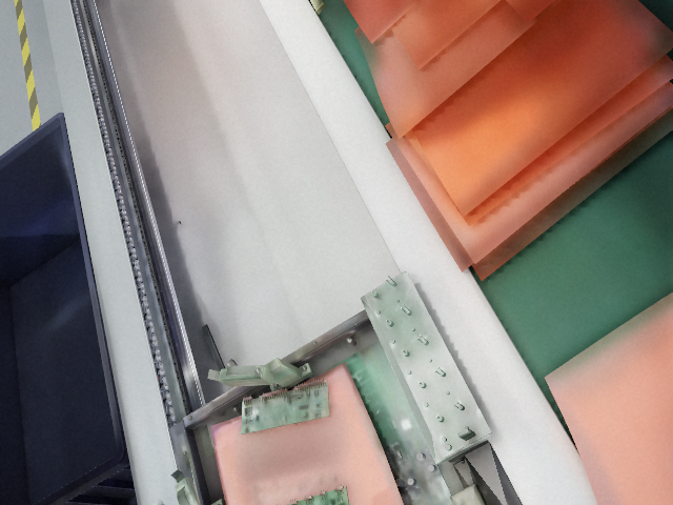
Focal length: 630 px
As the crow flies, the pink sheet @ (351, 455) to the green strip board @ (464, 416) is 11.3 centimetres.
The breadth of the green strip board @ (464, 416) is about 4.5 centimetres.
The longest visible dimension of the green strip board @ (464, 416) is 16.2 centimetres.
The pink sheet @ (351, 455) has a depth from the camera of 56.6 centimetres.
